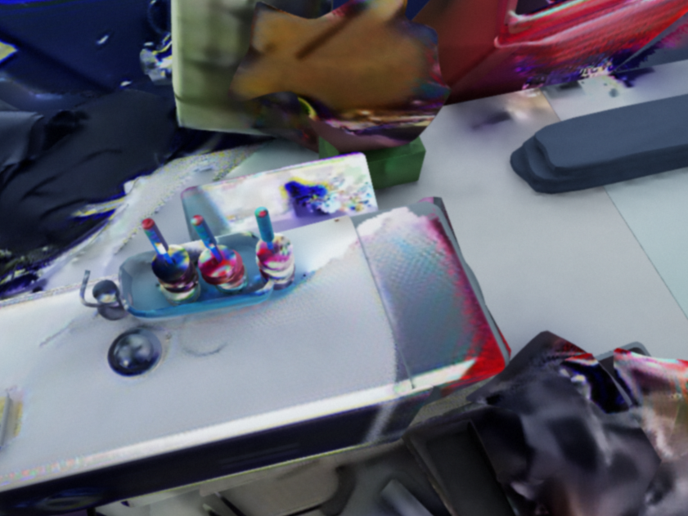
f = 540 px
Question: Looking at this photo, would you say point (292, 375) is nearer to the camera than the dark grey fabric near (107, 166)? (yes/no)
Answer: Yes.

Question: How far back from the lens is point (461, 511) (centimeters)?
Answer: About 47.1 cm.

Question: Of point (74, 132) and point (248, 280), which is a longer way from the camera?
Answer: Point (74, 132).

